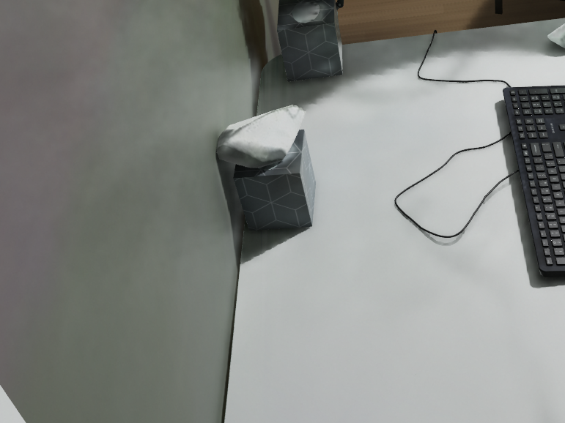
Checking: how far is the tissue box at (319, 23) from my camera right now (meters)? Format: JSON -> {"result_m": 1.76}
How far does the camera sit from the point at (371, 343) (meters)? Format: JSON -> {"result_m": 1.36}
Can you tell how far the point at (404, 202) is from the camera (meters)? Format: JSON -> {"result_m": 1.56}
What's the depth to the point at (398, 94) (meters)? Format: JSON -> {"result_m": 1.77}
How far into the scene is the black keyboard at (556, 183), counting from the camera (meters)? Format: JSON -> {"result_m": 1.50}
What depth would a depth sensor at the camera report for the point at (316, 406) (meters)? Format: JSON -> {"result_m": 1.30}
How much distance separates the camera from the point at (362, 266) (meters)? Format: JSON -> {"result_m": 1.47}
